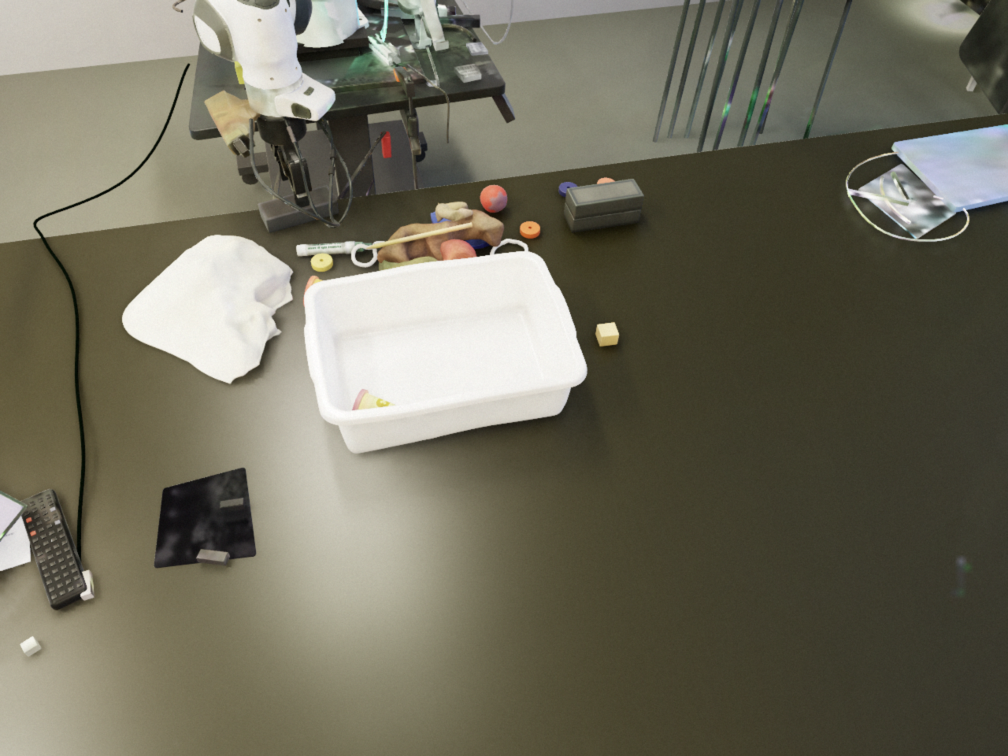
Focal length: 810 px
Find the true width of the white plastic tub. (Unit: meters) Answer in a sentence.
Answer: Measured across, the white plastic tub comes to 0.37 metres.
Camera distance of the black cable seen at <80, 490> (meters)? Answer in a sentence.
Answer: The image puts the black cable seen at <80, 490> at a depth of 1.05 metres.
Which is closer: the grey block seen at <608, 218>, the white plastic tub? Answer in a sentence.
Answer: Between the white plastic tub and the grey block seen at <608, 218>, the nearer to the camera turns out to be the white plastic tub.
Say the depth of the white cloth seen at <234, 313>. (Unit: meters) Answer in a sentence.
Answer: Measured from the camera, the white cloth seen at <234, 313> is 1.22 metres away.
